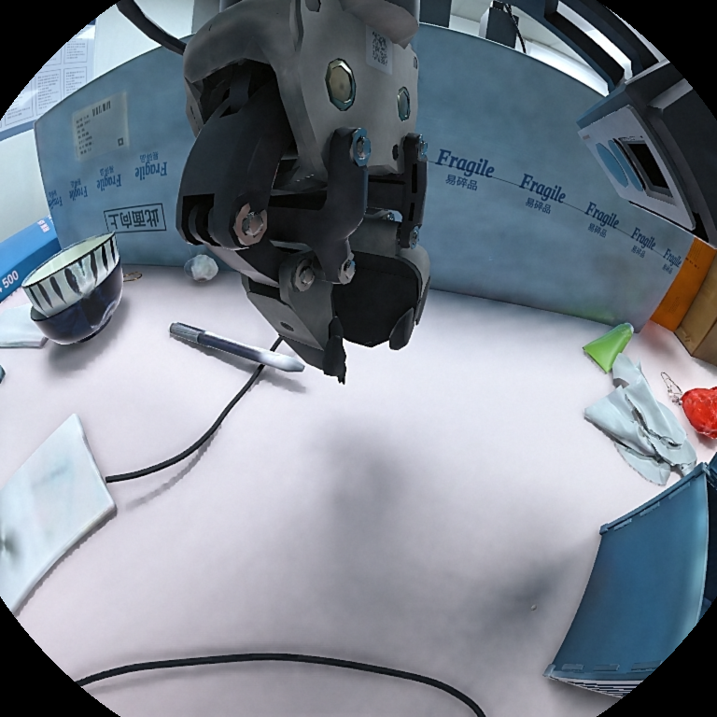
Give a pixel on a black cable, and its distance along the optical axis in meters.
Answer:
(288, 658), 0.077 meters

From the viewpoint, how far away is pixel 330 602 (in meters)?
0.108

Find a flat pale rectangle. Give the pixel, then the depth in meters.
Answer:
(47, 484), 0.104 meters

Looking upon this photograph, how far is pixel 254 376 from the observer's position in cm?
19.7

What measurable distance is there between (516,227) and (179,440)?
0.340 m

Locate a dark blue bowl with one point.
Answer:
[108,291]

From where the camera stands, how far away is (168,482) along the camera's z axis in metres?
0.139

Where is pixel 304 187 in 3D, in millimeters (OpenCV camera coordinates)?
(-12, -39, 60)

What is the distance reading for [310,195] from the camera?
61 mm

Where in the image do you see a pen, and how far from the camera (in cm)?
(265, 359), 19.4 cm

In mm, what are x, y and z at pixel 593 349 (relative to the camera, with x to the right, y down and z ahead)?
(269, -10, 266)

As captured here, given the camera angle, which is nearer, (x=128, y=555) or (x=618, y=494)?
(x=128, y=555)

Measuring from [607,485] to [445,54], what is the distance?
1.208ft

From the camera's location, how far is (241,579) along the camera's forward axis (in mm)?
110

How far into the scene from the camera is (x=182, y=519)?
0.412 ft

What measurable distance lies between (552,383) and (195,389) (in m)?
0.295

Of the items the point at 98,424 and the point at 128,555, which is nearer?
the point at 128,555

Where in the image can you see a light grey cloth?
(653, 446)

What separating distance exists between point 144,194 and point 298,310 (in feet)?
1.094

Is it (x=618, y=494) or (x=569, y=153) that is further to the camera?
(x=569, y=153)

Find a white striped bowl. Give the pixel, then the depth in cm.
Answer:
(52,286), 14.3 cm

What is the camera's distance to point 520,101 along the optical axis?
6.37 inches

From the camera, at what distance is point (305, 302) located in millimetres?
81
